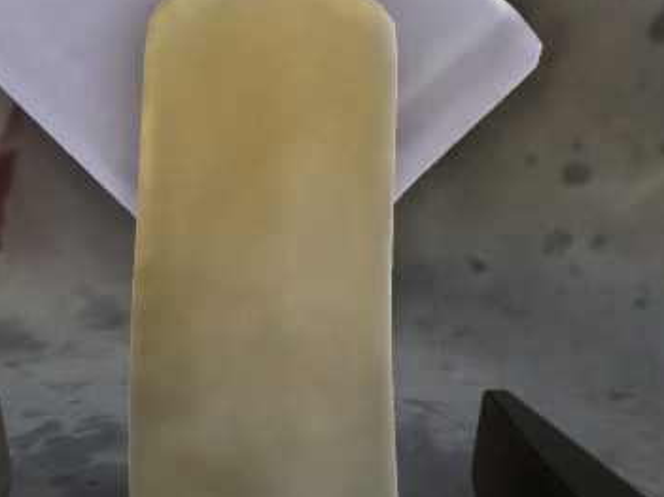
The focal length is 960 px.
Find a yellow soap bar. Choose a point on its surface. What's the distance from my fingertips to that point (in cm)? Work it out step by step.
Where the fingertips would meet: pixel (241, 429), depth ≈ 11.8 cm
Yellow soap bar: pixel (284, 119), depth ≈ 13.3 cm
Forward = object depth - fingertip depth = 13.3 - 11.8 = 1.5 cm
Right of the fingertips ≈ 0.6 cm
Down from the fingertips ≈ -4.0 cm
Straight-line distance = √(forward² + right² + down²) = √(1.5² + 0.6² + (-4.0)²) = 4.3 cm
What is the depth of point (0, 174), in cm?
16.4
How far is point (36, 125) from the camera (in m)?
0.164
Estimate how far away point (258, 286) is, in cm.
13.2
